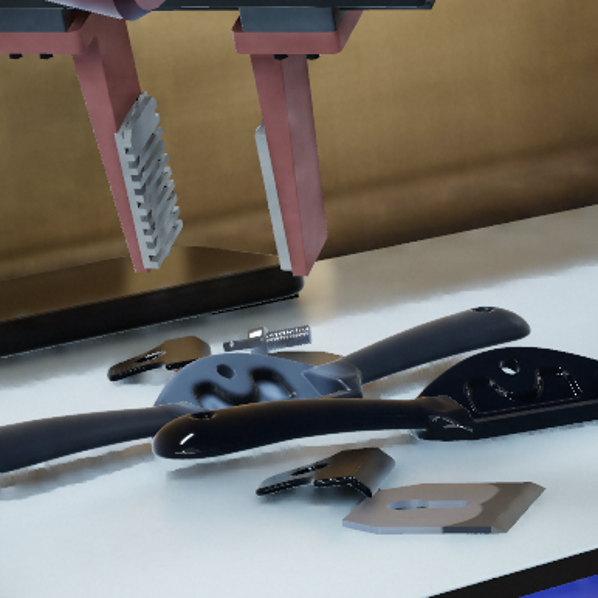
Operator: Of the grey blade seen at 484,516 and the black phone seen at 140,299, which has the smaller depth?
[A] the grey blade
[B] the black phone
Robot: [A]
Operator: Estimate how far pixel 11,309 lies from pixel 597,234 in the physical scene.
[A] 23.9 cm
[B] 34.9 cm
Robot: [A]
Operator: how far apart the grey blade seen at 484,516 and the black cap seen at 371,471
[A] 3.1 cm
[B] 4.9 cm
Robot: [B]
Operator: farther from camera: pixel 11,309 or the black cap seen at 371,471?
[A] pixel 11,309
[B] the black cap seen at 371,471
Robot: [A]
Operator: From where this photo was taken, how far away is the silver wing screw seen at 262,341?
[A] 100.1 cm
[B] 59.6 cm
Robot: [A]
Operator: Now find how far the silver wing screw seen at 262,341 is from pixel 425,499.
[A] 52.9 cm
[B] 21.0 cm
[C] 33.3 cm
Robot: [B]
